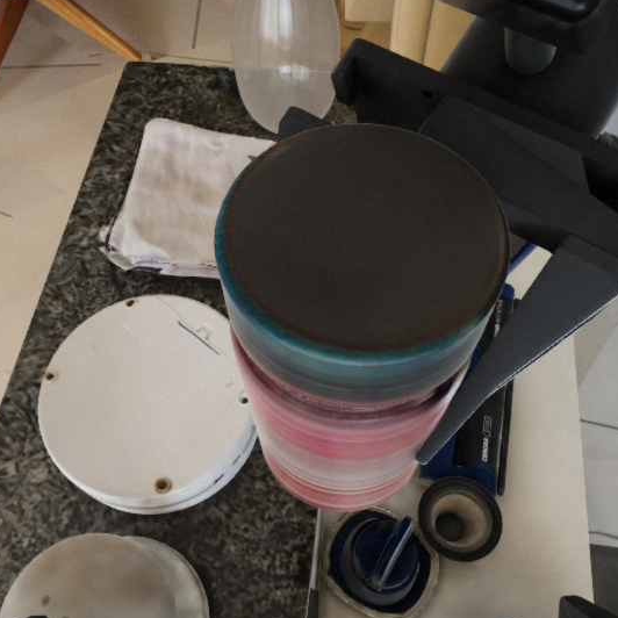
* **depth at the dark blue vacuum attachment at <365, 553>:** 498 mm
* **the round filter at <450, 516> camera range:** 576 mm
* **farthest of pixel <387, 376> and pixel <129, 86>:** pixel <129, 86>
* **measured depth of pixel <472, 426>:** 579 mm
* **deeper object, pixel <136, 145> vs pixel <178, 474>:** pixel <136, 145>
* **pixel <293, 468> observed depth:** 201 mm
* **d(the round filter at <450, 516>, the dark blue vacuum attachment at <365, 553>):** 116 mm
